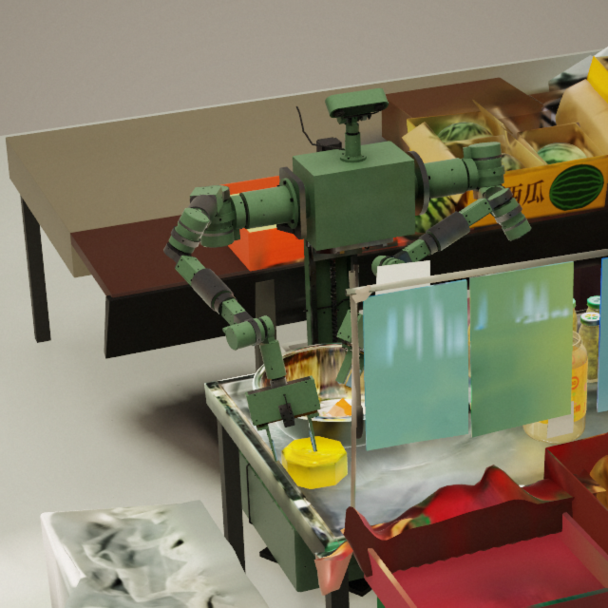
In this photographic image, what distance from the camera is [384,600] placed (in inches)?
147.40

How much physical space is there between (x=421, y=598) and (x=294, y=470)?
1.775ft

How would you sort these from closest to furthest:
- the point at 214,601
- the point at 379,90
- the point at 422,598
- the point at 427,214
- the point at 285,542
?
the point at 422,598 < the point at 214,601 < the point at 379,90 < the point at 285,542 < the point at 427,214

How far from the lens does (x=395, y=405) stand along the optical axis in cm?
388.0

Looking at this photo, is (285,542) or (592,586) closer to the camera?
(592,586)

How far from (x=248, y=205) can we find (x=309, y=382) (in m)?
0.70

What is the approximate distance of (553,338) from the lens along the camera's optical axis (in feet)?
12.87

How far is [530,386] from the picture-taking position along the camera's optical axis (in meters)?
3.95

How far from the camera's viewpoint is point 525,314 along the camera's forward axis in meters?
3.88

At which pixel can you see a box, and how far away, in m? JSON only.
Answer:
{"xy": [108, 541], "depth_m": 4.504}

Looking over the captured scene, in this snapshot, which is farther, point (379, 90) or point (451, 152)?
point (451, 152)

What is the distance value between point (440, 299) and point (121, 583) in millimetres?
1080

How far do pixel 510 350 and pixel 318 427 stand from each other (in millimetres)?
566

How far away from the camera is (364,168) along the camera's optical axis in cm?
473.3

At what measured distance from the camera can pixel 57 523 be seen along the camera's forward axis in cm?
455.6

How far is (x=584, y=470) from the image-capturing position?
4.01 metres

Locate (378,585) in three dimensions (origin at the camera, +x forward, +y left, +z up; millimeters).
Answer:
(3762, -148, -559)

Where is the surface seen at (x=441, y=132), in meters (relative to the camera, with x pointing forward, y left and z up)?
(5.693, -0.412, 0.515)
